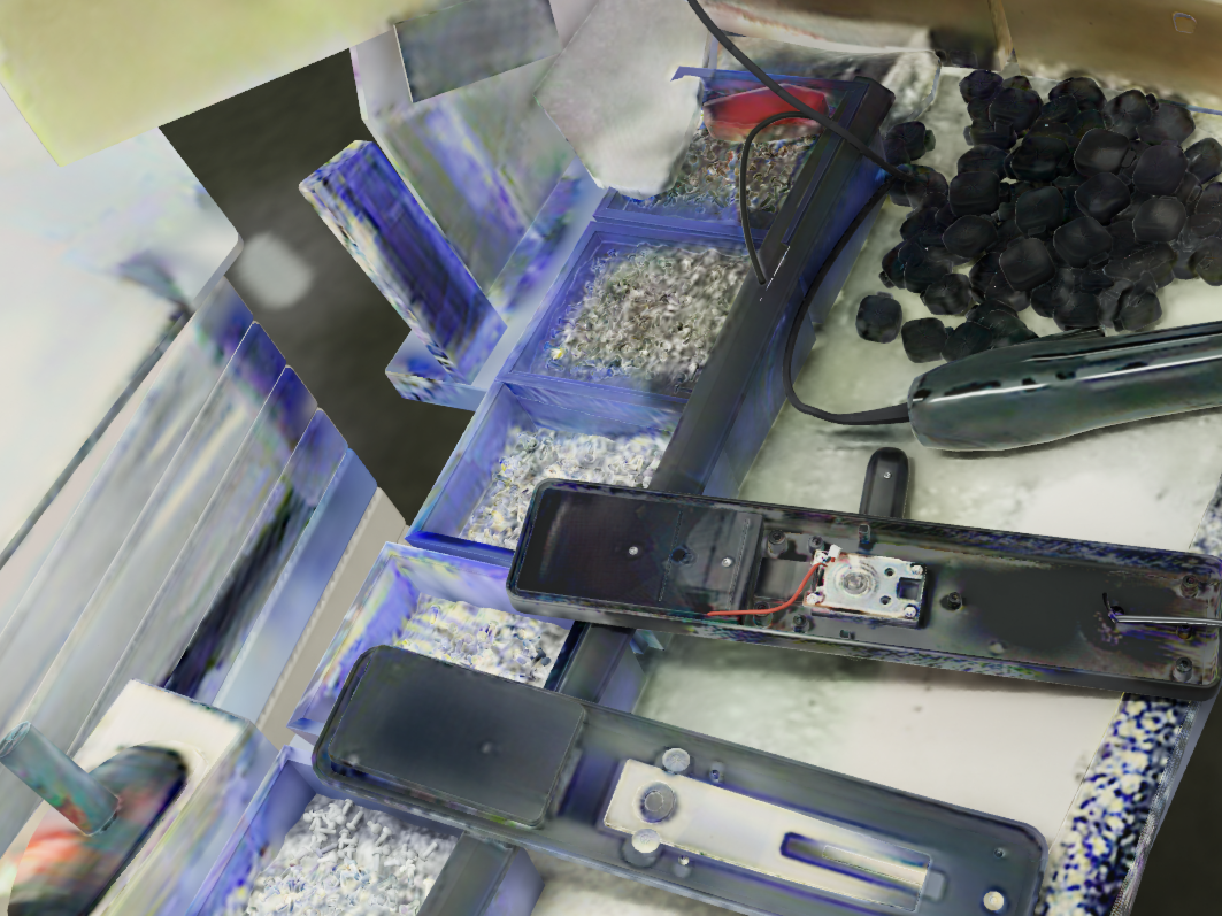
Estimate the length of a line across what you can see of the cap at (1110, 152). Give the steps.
Actual size ≈ 3.4 cm
Edge pixels: (1075, 152), (1135, 152)
Size in the image = 1135 - 1075 = 60 px
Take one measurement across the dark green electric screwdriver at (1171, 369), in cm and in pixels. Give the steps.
Actual size ≈ 4.4 cm
Edge pixels: (1163, 328), (1180, 412)
Size in the image = √((1180 - 1163)² + (412 - 328)²) = 86 px
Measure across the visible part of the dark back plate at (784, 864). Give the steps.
Actual size ≈ 34.2 cm
Edge pixels: (330, 713), (1034, 910)
Size in the image = √((1034 - 330)² + (910 - 713)²) = 731 px
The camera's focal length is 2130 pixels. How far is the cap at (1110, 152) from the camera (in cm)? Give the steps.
Distance = focal length · actual size / size in the image = 2130 · 3.4 / 60 = 120.7 cm
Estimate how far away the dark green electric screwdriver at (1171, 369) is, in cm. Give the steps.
Distance = focal length · actual size / size in the image = 2130 · 4.4 / 86 = 109.0 cm
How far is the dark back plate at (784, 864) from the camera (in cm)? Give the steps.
Distance = focal length · actual size / size in the image = 2130 · 34.2 / 731 = 99.7 cm
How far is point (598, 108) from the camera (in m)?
1.337
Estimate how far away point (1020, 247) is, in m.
1.200
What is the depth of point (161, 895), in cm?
110.0
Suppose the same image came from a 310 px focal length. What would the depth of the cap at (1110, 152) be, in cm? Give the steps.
Distance = focal length · actual size / size in the image = 310 · 3.4 / 60 = 17.6 cm
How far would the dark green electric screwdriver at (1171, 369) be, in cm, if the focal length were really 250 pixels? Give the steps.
Distance = focal length · actual size / size in the image = 250 · 4.4 / 86 = 12.8 cm
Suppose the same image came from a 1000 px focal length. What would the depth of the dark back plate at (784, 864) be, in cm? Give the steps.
Distance = focal length · actual size / size in the image = 1000 · 34.2 / 731 = 46.8 cm
